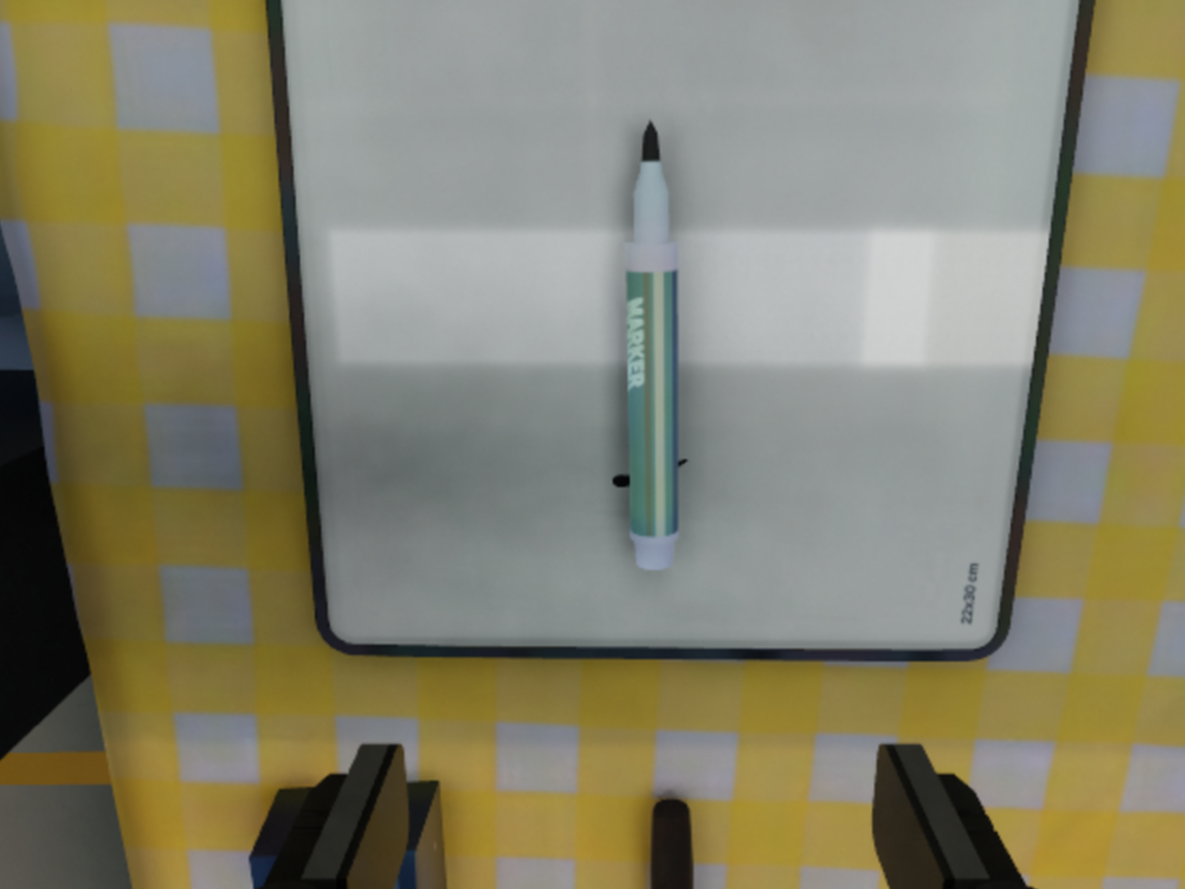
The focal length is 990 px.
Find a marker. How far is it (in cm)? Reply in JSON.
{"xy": [647, 371], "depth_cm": 28.7}
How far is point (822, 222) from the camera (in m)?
0.290
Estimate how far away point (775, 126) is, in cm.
28.3
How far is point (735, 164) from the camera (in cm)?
28.6
